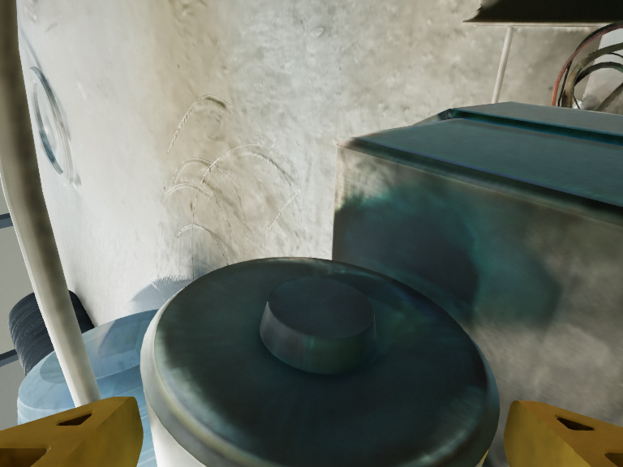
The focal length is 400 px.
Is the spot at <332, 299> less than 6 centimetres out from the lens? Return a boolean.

false

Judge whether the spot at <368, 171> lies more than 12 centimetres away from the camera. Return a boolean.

true

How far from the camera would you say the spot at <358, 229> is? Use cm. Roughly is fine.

18 centimetres

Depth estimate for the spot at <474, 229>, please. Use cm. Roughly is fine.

14 centimetres

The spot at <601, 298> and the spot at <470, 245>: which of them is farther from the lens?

the spot at <470, 245>

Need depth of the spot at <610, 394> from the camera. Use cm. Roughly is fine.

12 centimetres

